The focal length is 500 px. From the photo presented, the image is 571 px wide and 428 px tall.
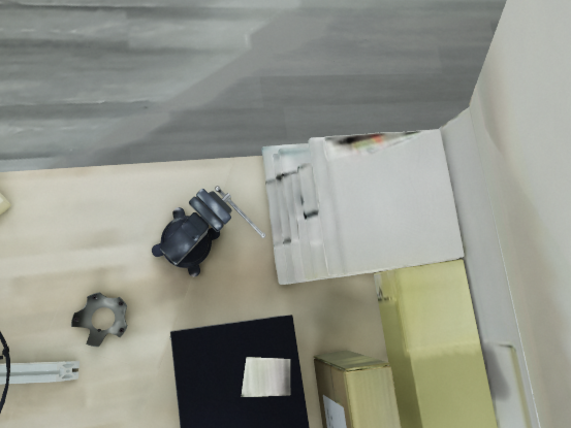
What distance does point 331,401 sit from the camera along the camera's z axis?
1098 millimetres

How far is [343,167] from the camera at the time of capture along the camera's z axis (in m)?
1.18

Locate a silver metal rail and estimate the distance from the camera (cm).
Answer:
[41,375], 106.7 cm

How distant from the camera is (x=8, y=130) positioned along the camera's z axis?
202.4 centimetres

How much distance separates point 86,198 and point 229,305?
41.7 cm

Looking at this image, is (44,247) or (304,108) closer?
(44,247)

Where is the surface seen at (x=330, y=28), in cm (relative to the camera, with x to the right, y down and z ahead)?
(22.1, -90.2, 241.9)

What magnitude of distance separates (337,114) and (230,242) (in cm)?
127.7

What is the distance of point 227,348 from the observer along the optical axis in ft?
3.43

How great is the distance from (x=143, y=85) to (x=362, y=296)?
1.42 m

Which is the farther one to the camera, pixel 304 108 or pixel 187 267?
pixel 304 108

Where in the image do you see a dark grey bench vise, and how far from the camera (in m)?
(185, 249), 1.106 m

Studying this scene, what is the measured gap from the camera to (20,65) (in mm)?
2081

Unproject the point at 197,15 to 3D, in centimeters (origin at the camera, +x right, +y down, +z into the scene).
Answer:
(-39.6, -89.9, 228.6)

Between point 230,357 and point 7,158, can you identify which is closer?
point 230,357

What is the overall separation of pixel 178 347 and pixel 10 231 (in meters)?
0.47

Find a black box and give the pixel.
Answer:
(244, 415)

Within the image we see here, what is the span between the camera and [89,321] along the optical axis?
113.6 centimetres

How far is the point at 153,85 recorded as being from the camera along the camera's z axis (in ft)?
7.15

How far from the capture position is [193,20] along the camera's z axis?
2278 millimetres
